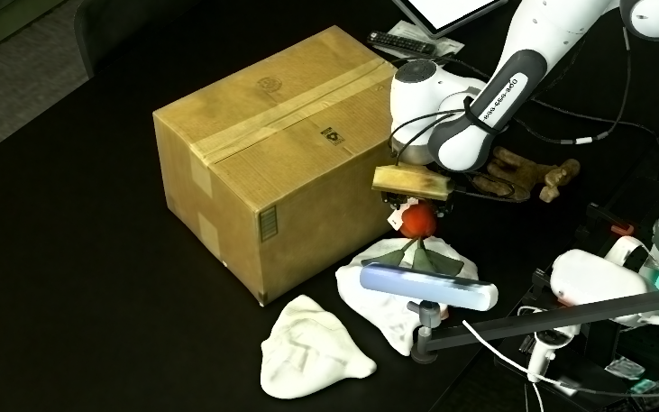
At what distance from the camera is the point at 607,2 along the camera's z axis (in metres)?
1.626

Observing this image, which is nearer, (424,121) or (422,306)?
(422,306)

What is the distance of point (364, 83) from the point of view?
2200mm

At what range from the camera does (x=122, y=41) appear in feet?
9.291

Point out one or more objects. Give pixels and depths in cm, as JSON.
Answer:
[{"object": "remote control", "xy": [380, 40], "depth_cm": 272.5}, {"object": "cardboard box", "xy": [291, 210], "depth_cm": 201.9}, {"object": "white vr headset", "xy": [588, 270], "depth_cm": 181.0}, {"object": "brown plush toy", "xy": [510, 168], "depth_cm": 236.2}, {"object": "crumpled cloth", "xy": [287, 372], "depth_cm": 197.5}]

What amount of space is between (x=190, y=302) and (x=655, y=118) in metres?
1.149

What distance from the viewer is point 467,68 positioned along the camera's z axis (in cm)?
266.4

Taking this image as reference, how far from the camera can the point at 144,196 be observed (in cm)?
237.7

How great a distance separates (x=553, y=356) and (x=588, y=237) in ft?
1.252

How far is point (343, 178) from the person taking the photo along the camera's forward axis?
2.064m

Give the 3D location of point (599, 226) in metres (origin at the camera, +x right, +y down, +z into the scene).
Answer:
(0.543, 0.042, 2.196)

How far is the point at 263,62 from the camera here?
2.262m

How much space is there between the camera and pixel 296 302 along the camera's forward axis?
2.094m

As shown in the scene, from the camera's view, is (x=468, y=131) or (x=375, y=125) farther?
(x=375, y=125)

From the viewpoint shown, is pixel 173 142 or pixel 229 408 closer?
pixel 229 408

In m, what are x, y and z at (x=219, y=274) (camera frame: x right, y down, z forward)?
(-0.223, 0.139, 2.205)

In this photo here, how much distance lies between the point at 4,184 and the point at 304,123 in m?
0.746

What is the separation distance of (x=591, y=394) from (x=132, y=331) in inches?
34.20
